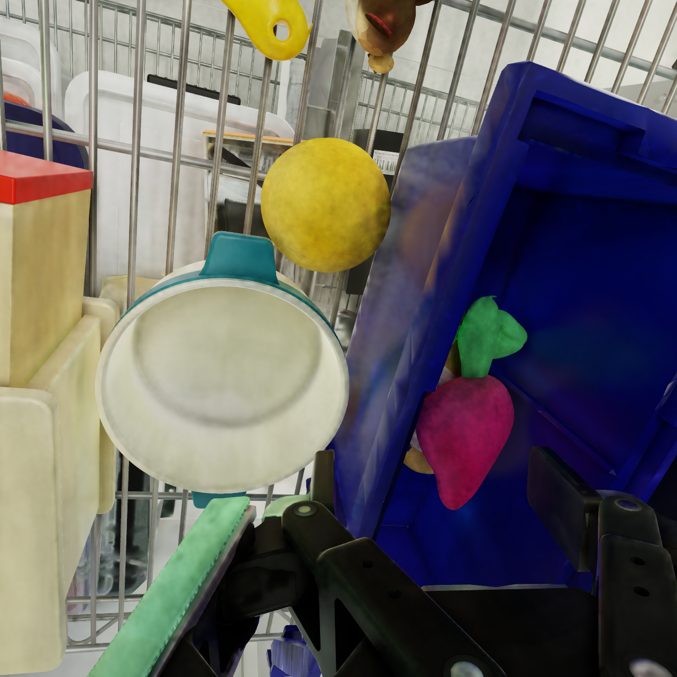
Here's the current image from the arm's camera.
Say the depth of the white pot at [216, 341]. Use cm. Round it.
28 centimetres
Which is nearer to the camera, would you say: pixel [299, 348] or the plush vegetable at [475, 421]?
the plush vegetable at [475, 421]
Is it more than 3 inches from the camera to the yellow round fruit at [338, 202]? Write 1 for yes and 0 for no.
1
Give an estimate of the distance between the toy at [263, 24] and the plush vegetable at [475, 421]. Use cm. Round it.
22 centimetres
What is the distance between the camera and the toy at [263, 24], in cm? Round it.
21 centimetres
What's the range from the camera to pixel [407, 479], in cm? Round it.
35 centimetres
